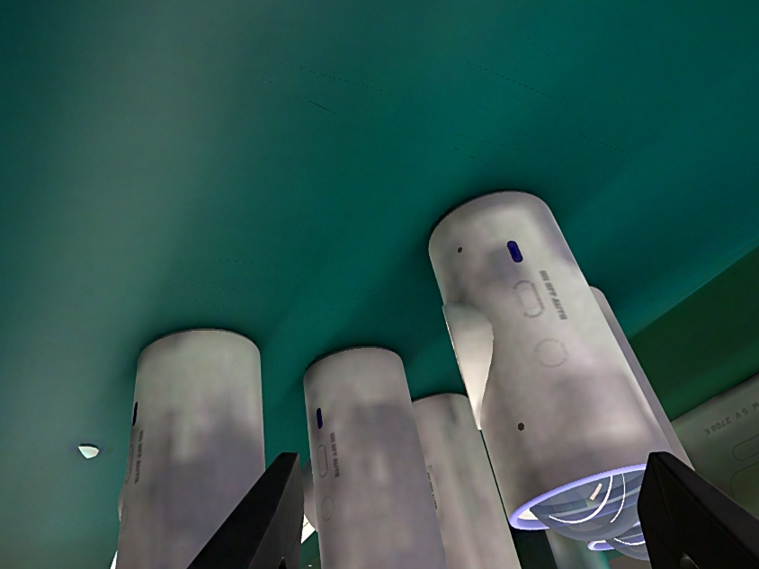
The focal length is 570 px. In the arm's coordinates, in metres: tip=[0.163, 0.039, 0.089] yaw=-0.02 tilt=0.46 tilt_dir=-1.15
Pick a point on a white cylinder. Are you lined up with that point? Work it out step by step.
White cylinder: at (559, 349)
Going straight down, the gripper lands at: (372, 111)
Gap right in the picture ≈ 0.040 m
Gap up in the picture ≈ -0.040 m
Picture right, in the arm's axes = (cos(yaw), sin(yaw)) = (cos(-0.02), sin(-0.02)) = (1.000, -0.020)
Picture up, in the arm's axes = (-sin(yaw), cos(yaw)) = (0.020, 1.000)
Move = gap right × picture right + gap up × picture up = 0.040 × (1.000, -0.020) + (-0.040) × (0.020, 1.000) = (0.039, -0.041) m
Target = tip + move = (0.163, 0.039) + (0.039, -0.041) = (0.202, -0.002) m
Length of the move = √(0.039² + (-0.041)²) = 0.057 m
Lined up (within 0.02 m)? 0.057 ≥ 0.02, so no
